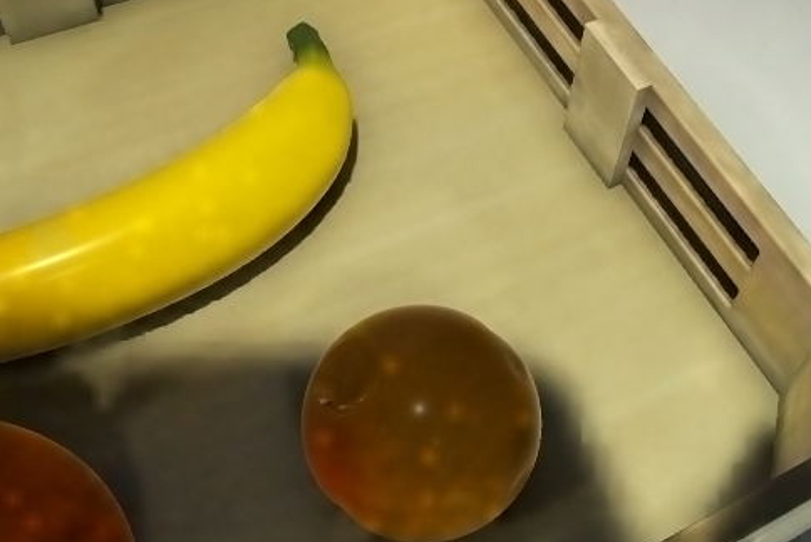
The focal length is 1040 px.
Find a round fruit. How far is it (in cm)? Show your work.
Position in the image: (413, 400)
Edges: (331, 345), (512, 501)
Size in the image = sqrt((512 - 331)^2 + (501 - 345)^2) = 239 px
Actual size ≈ 5.9 cm
Depth = focal length * actual size / size in the image = 1040 * 5.9 / 239 = 25.7 cm
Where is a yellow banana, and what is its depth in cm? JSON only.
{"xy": [98, 286], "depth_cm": 27.5}
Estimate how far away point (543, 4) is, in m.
0.35
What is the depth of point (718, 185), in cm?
30.1
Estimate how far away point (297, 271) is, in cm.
31.9
